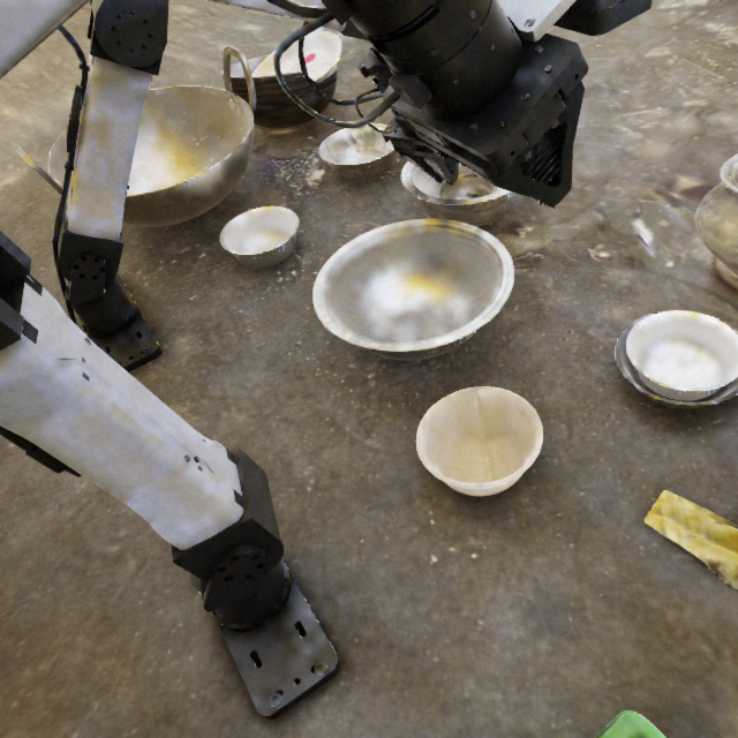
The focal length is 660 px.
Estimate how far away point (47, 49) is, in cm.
167.7
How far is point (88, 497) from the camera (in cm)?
66.8
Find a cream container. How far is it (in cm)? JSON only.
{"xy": [456, 449], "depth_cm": 64.2}
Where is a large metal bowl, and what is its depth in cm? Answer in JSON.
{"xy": [186, 165], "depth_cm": 107.0}
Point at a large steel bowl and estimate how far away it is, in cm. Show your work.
Location: (405, 311)
Edge pixels: (313, 290), (511, 290)
Apparent span = 511 − 313 = 198 px
True span ≈ 21.8 cm
Distance = focal length × true span / apparent span = 660 × 21.8 / 198 = 72.7 cm
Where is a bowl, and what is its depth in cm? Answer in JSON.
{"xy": [702, 341], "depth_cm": 67.5}
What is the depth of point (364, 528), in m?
0.599
